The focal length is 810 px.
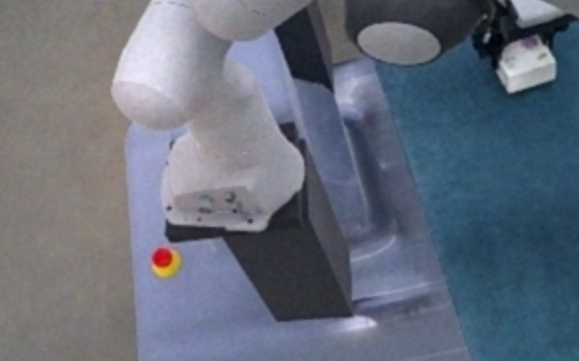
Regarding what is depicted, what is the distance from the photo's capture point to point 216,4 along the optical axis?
0.795 meters

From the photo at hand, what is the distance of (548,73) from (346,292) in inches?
20.41

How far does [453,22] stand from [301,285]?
0.802 m

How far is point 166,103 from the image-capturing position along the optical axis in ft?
2.893

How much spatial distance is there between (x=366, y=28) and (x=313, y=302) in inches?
33.72

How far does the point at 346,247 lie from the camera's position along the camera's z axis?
1.581 metres

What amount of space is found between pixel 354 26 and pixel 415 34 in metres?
0.051

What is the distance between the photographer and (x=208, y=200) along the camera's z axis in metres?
1.164

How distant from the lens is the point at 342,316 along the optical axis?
4.994 ft

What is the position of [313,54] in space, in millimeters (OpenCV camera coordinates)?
(46, -255, 1660)

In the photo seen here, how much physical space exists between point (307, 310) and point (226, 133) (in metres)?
0.554

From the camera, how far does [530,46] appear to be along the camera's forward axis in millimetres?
1203

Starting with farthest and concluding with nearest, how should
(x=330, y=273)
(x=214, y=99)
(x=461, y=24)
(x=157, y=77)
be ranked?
(x=330, y=273)
(x=214, y=99)
(x=157, y=77)
(x=461, y=24)

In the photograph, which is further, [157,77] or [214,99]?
[214,99]

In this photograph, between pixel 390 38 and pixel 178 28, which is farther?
pixel 178 28

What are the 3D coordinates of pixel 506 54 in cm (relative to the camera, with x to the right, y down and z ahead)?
(30.3, -18.0, 120.4)

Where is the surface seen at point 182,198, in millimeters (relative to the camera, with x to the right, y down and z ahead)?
(-156, 27, 1185)

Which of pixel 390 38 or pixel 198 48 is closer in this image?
pixel 390 38

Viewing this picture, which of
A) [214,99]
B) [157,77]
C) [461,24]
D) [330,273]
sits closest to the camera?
[461,24]

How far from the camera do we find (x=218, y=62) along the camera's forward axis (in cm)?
93.2

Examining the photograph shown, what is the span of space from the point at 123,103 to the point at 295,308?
0.700m

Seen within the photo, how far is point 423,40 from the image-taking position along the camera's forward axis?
677mm

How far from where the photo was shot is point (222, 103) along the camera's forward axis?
3.192ft
